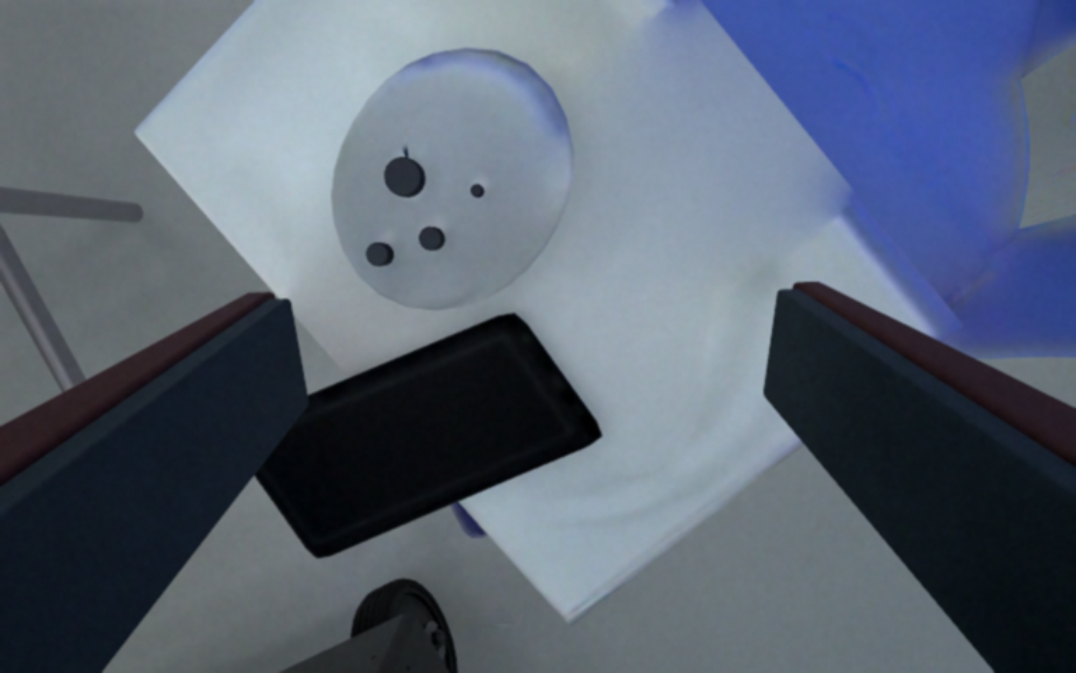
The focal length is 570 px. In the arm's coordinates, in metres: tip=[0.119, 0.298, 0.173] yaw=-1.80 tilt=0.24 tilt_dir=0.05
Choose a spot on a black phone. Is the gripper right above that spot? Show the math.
Black phone: pixel (381, 435)
Going straight down, the gripper lands at: (554, 285)
Error right in the image ≈ -0.072 m
Error up in the image ≈ -0.061 m
Image right, in the arm's axes = (cos(yaw), sin(yaw)) = (cos(-1.80), sin(-1.80)) = (-0.227, -0.974)
Image up, in the arm's axes = (-sin(yaw), cos(yaw)) = (0.974, -0.227)
Move = error right × image right + error up × image up = -0.072 × (-0.227, -0.974) + (-0.061) × (0.974, -0.227) = (-0.043, 0.084) m
New position = tip + move = (0.119, 0.298) + (-0.043, 0.084) = (0.076, 0.382) m
Distance to move = √((-0.043)² + 0.084²) = 0.094 m
Lined up (within 0.02 m)? 0.094 ≥ 0.02, so no
